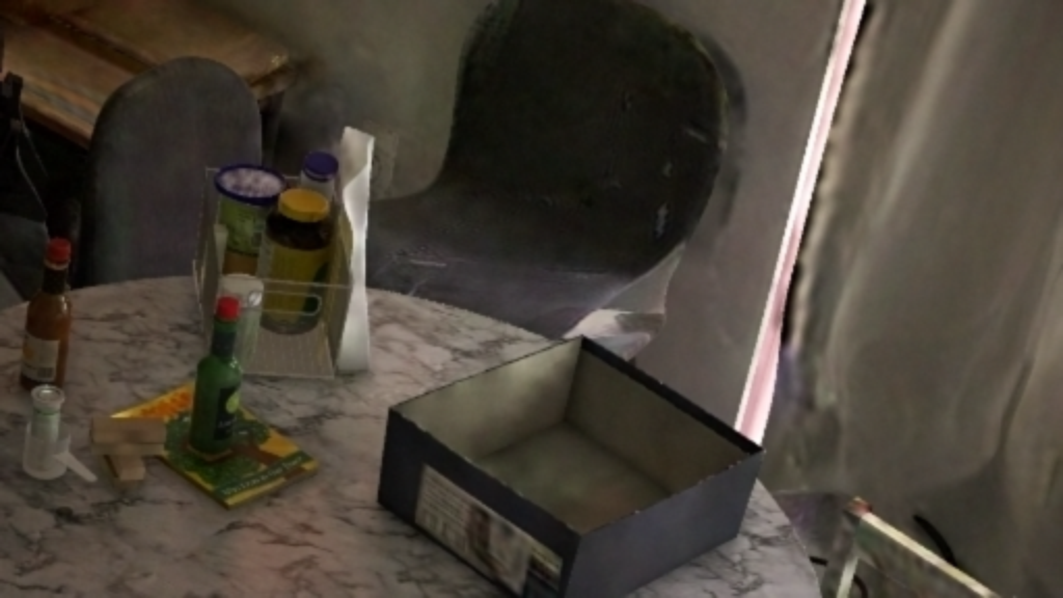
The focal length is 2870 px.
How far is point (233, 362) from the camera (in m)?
2.990
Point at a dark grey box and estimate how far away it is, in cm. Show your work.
Pixel: (567, 435)
Opposite edges: (434, 390), (693, 559)
Size in the image = sqrt((693 - 434)**2 + (559 - 390)**2) = 309 px
Physical size ~ 32.6 cm
Depth = focal length * physical size / size in the image = 2870 * 32.6 / 309 = 302.8 cm
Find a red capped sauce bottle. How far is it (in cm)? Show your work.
Pixel: (48, 314)
Opposite edges: (25, 321), (72, 327)
Size in the image = sqrt((72 - 25)**2 + (327 - 321)**2) = 47 px
Physical size ~ 5.0 cm
Depth = focal length * physical size / size in the image = 2870 * 5.0 / 47 = 305.3 cm
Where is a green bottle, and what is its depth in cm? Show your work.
Pixel: (216, 399)
Opposite edges: (195, 381), (240, 387)
Size in the image = sqrt((240 - 195)**2 + (387 - 381)**2) = 45 px
Physical size ~ 4.7 cm
Depth = focal length * physical size / size in the image = 2870 * 4.7 / 45 = 299.8 cm
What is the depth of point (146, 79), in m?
3.669
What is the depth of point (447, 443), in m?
3.078
